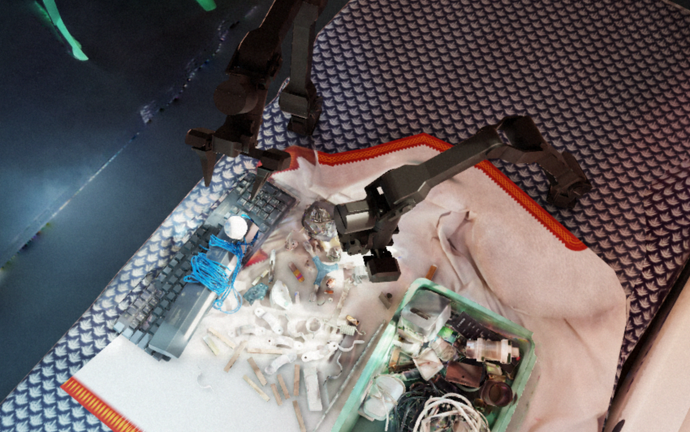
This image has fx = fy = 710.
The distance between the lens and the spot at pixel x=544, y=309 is 4.9 ft.
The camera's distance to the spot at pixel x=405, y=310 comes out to 4.7 ft.
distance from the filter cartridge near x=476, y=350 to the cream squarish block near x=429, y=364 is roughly 0.3 ft
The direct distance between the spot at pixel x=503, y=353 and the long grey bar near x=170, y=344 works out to 2.1 ft.
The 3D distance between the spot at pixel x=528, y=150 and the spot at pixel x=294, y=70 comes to 1.8 ft.
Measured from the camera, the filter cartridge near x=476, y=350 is 4.6 ft away.
